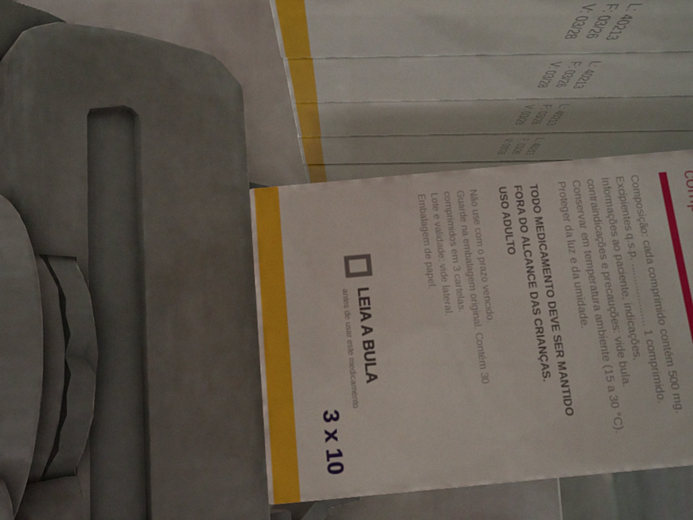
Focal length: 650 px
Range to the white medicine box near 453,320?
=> 14.4 centimetres
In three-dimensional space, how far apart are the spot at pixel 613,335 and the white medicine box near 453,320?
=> 3.5 centimetres
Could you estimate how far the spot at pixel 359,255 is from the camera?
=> 14.8 centimetres
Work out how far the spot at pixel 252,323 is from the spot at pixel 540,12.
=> 11.9 centimetres
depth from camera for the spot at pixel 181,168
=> 19.3 centimetres
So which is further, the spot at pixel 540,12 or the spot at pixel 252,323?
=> The spot at pixel 252,323
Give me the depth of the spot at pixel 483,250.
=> 14.8 centimetres
